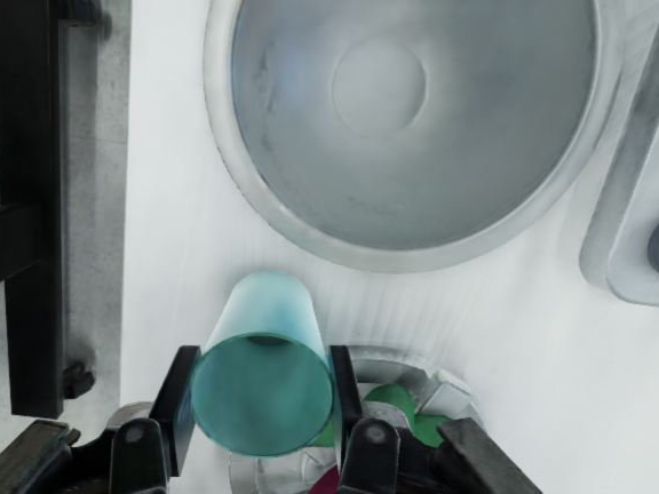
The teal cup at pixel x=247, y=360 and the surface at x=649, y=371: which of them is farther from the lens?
The surface at x=649, y=371
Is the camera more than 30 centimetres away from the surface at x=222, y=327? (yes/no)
No
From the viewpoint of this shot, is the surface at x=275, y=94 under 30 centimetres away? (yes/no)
Yes
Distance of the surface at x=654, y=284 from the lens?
19.5 centimetres
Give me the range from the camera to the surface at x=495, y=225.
19.5 centimetres
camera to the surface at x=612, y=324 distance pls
21.8 centimetres
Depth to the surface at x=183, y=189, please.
18.1 centimetres
